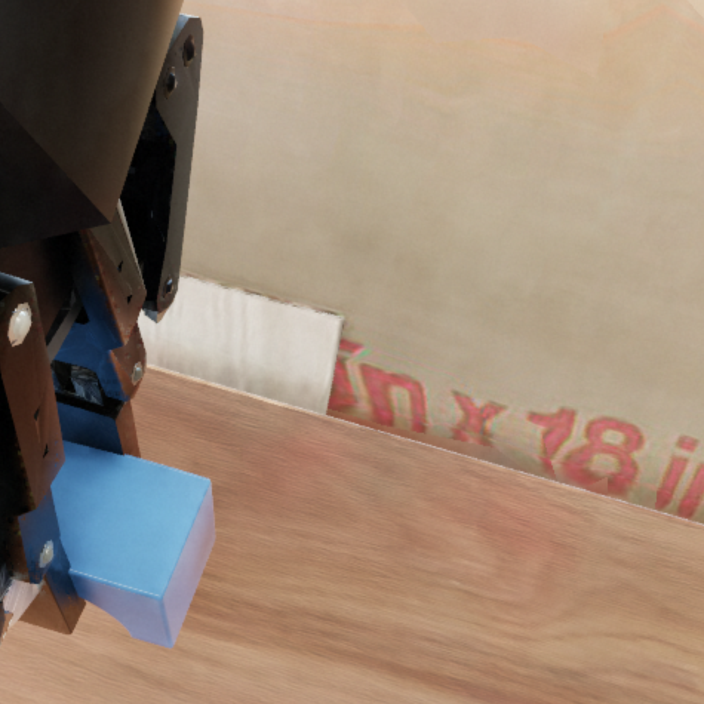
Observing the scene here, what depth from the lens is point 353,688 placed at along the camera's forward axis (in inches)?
10.82

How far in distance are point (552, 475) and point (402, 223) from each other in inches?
4.67

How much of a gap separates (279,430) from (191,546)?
0.459 ft

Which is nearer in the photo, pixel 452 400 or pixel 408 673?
pixel 408 673

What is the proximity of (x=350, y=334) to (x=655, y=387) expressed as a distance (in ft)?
0.36

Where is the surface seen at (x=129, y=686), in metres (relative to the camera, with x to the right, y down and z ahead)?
(-0.067, 0.101, 0.270)

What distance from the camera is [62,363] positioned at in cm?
18.2

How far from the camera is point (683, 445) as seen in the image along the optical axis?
1.069 feet

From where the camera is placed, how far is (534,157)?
0.913 ft

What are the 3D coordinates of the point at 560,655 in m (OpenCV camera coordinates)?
(0.067, 0.097, 0.287)

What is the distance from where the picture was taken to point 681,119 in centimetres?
26.1

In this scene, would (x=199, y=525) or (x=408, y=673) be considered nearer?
(x=199, y=525)

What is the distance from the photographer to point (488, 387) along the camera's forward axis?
0.33 m

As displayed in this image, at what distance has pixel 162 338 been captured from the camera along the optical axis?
35.9cm

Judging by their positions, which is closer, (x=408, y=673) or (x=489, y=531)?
(x=408, y=673)

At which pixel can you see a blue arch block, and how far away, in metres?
[132,525], 0.186 metres

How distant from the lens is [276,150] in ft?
0.98
